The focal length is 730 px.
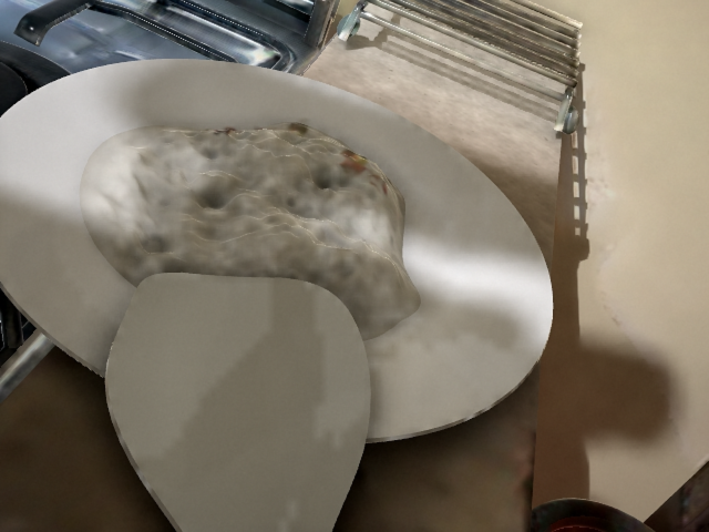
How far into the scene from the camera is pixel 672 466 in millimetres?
821

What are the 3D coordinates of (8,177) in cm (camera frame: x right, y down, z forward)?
(-12.0, -3.0, 25.2)

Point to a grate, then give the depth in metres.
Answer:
(27, 27), 0.418 metres

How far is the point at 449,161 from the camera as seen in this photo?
1.172 ft

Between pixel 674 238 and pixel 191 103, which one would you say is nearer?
pixel 191 103

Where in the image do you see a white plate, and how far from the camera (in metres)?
(476,344), 0.264 metres

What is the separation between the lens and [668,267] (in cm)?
68.3

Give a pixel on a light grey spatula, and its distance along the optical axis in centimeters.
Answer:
(223,408), 20.0 centimeters

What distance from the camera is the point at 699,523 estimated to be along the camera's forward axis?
34.40 inches

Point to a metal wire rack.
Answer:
[571,51]

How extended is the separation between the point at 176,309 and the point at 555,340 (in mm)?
612

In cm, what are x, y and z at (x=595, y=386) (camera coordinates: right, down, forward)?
(25.9, 12.9, 78.5)

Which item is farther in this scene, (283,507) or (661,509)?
(661,509)

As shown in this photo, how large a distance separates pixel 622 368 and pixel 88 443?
66.5cm

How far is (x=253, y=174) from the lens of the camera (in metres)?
0.299

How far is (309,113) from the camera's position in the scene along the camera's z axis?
0.359 m

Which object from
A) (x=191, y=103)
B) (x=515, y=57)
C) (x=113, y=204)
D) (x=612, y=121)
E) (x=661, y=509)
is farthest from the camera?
(x=661, y=509)

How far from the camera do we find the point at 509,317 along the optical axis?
279 mm

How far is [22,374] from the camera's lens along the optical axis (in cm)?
27.6

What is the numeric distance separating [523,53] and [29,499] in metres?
0.382
